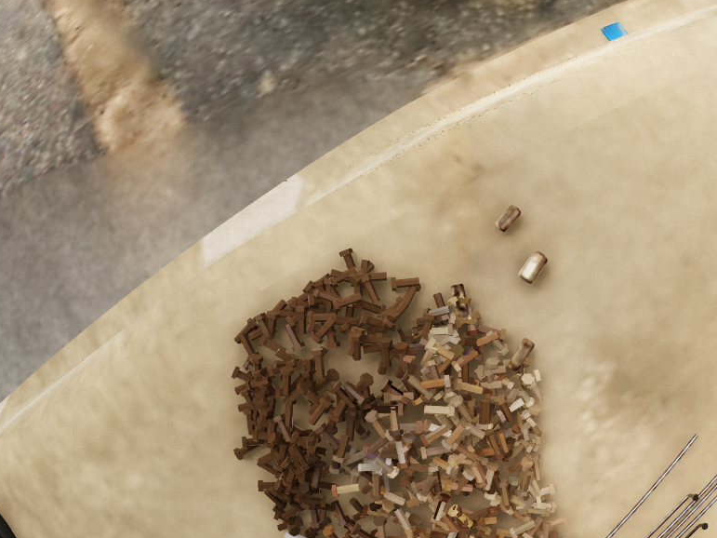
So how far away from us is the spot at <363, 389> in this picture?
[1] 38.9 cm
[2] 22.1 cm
2
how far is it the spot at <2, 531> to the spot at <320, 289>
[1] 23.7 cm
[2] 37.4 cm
1
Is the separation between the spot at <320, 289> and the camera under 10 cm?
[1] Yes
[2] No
2
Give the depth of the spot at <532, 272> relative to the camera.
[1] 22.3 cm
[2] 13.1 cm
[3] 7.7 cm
1
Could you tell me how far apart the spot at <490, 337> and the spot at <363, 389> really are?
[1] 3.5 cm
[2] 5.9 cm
2
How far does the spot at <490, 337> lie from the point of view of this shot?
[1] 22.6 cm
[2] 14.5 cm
1
